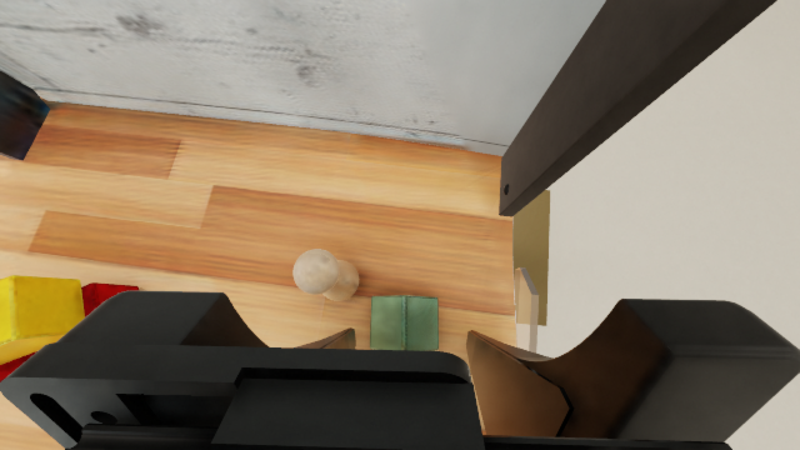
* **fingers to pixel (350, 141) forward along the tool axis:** 10.4 cm.
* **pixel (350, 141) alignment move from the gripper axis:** 4.3 cm left, 7.0 cm up.
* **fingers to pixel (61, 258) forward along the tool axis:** 4.3 cm.
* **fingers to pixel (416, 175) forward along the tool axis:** 8.7 cm.
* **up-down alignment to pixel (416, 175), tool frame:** 5.3 cm up.
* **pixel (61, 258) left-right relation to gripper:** Left.
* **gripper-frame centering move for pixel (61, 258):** 22.0 cm left, 1.3 cm up.
